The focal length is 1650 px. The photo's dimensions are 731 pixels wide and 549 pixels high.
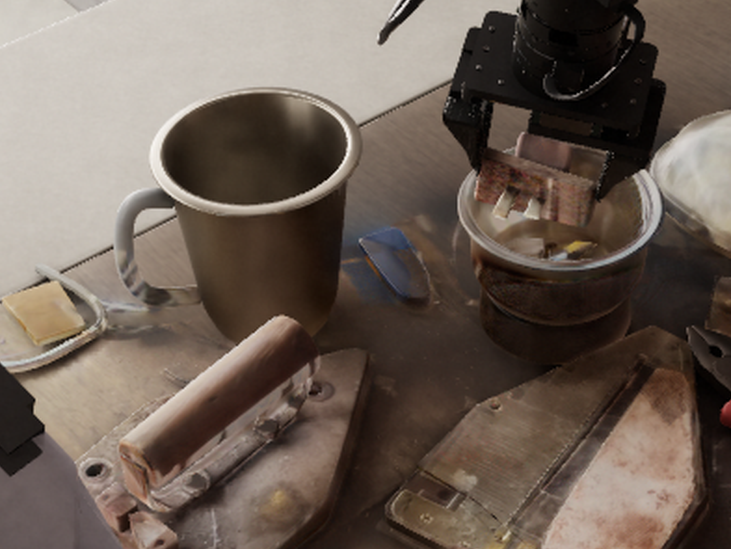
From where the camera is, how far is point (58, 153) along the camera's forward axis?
1.365m

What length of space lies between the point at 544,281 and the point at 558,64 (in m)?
0.221

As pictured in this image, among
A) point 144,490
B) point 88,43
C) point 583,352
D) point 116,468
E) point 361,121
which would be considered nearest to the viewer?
point 144,490

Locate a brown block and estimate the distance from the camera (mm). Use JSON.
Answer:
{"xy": [532, 194], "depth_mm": 1032}

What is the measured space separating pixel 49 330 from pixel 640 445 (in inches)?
16.86

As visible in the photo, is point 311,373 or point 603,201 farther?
point 603,201

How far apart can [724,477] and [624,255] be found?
0.155m

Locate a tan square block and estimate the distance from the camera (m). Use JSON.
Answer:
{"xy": [54, 319], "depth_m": 1.198}

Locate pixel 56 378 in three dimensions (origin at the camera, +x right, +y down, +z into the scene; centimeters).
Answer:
(-21.9, 7.4, 116.2)

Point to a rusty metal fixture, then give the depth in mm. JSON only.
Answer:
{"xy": [185, 475], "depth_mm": 1059}

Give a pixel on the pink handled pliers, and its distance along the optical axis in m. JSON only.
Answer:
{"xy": [730, 367], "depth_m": 1.128}

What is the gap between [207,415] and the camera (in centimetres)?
100.2

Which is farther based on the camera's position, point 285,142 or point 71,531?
point 285,142

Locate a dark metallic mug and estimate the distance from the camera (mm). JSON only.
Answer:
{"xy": [244, 233], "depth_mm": 1079}

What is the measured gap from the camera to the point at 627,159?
953 mm

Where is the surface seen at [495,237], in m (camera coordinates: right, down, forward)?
(0.093, -0.027, 1.192)

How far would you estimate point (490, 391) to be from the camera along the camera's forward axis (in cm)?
114.0

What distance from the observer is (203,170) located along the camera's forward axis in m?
1.169

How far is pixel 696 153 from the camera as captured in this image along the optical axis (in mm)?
1193

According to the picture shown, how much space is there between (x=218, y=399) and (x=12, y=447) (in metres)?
0.634

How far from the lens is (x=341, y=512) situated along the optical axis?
1061 millimetres

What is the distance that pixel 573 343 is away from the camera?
1.144 m

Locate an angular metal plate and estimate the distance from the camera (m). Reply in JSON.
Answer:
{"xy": [601, 494], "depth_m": 1.041}
